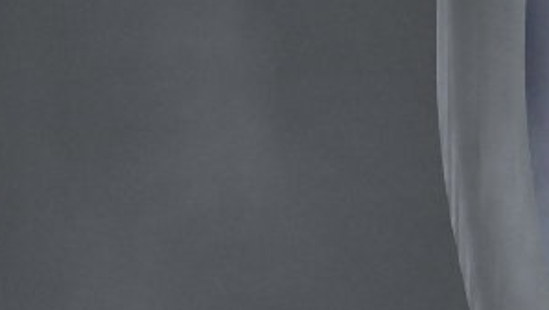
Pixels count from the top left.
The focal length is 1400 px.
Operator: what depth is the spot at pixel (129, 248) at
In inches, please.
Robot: 4.9 inches
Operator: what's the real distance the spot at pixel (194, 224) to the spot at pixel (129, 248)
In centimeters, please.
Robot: 0.6 centimeters
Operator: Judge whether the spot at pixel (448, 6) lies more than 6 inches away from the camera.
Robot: no
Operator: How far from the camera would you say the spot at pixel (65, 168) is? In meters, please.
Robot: 0.123 meters
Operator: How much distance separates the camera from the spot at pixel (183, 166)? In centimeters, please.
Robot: 12.3 centimeters
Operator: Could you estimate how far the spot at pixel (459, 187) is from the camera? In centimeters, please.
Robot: 7.5 centimeters
